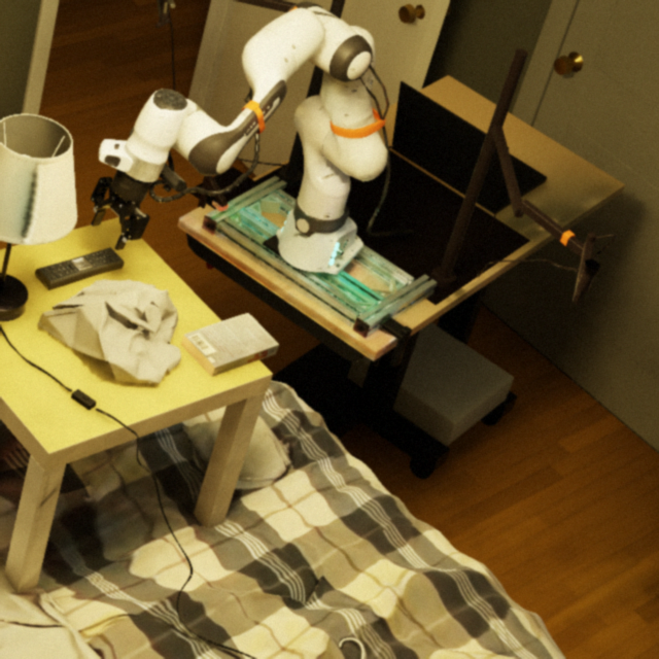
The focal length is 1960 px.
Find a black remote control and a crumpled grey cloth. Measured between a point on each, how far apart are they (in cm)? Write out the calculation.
Black remote control: at (49, 280), depth ≈ 400.8 cm
Crumpled grey cloth: at (132, 334), depth ≈ 387.6 cm
Gap across the image ≈ 21.2 cm
Depth gap = 400.8 - 387.6 = 13.2 cm
Straight-line distance = √(gap across the image² + depth gap²) = √(21.2² + 13.2²) = 25.0 cm
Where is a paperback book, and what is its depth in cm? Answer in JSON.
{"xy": [221, 354], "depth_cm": 396.1}
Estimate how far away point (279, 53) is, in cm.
398.5
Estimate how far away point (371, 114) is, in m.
4.335
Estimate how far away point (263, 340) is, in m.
4.028
